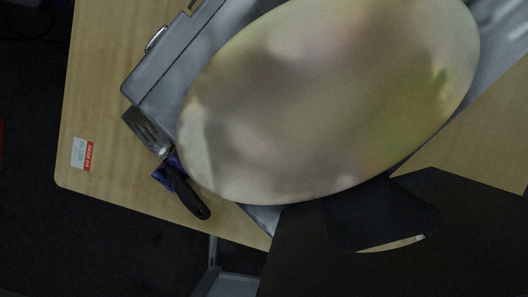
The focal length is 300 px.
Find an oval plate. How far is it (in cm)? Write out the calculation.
Pixel: (364, 79)
Edges: (181, 163), (474, 17)
Size in pixels = sqrt((474 - 181)^2 + (163 - 17)^2) = 327 px
Actual size: about 21.2 cm
Distance from the camera = focal length * actual size / size in pixels = 300 * 21.2 / 327 = 19.4 cm
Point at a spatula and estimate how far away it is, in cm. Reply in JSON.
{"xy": [176, 179], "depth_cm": 44.9}
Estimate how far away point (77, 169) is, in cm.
51.7
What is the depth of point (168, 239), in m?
1.441
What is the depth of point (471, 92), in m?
0.212
